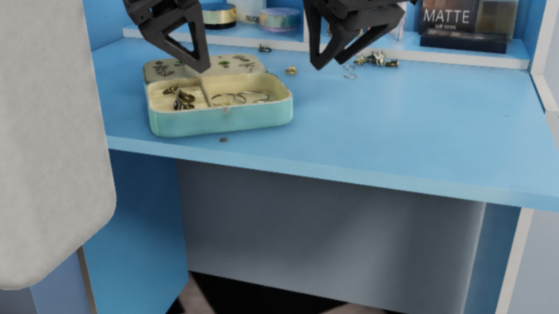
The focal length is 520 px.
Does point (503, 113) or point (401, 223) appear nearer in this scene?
point (503, 113)

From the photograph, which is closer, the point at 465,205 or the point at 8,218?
the point at 8,218

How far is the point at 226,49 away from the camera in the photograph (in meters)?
0.89

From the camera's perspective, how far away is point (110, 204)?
0.31 metres

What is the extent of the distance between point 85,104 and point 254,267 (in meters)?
1.11

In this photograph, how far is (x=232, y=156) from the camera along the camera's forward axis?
1.757 feet

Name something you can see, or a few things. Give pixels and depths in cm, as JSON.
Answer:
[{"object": "black eyeshadow palette", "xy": [435, 41], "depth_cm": 82.4}, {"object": "round cosmetic container", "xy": [285, 20], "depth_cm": 90.1}]

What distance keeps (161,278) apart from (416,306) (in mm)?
615

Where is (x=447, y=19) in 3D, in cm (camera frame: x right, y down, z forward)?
(28.6, -23.4, 88.3)

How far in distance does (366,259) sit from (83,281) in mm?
629

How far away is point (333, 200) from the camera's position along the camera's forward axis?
3.894ft

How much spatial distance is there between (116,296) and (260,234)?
38.1cm

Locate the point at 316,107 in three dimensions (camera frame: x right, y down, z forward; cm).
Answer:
(4.6, -6.2, 64.6)

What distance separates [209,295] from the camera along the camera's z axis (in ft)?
4.37

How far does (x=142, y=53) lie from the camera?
864 mm

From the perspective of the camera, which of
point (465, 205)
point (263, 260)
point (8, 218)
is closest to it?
point (8, 218)

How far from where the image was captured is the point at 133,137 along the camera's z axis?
569 mm

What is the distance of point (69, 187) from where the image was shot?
27.5cm
